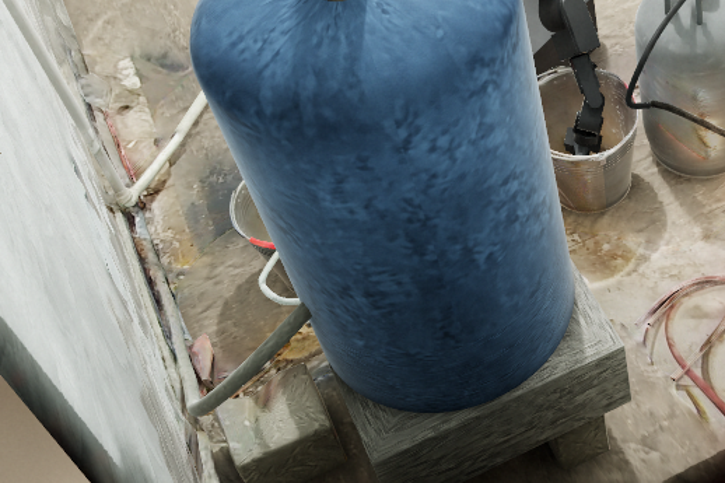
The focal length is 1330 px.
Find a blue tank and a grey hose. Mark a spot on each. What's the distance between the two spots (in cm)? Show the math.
Blue tank: at (356, 199), depth ≈ 235.1 cm
Grey hose: at (188, 380), depth ≈ 341.1 cm
Difference across the image ≈ 74.9 cm
Depth difference = 341.1 - 235.1 = 106.0 cm
Distance = √(difference across the image² + depth difference²) = √(74.9² + 106.0²) = 129.8 cm
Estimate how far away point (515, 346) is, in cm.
283.6
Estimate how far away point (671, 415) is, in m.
3.345
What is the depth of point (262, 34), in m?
2.299
